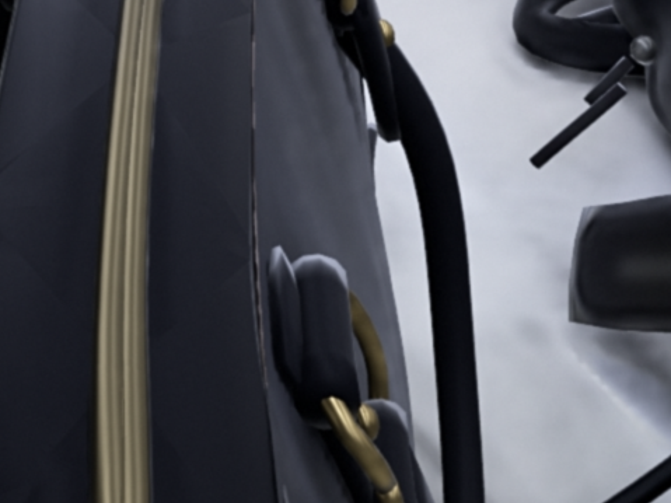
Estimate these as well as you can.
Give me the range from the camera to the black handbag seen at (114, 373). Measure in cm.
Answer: 20.4cm
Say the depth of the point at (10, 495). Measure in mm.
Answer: 191mm
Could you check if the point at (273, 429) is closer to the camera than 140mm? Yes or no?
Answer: No
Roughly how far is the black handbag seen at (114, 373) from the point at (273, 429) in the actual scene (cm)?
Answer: 2.2cm
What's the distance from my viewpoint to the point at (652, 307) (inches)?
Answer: 18.5in
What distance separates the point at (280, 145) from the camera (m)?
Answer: 0.279m
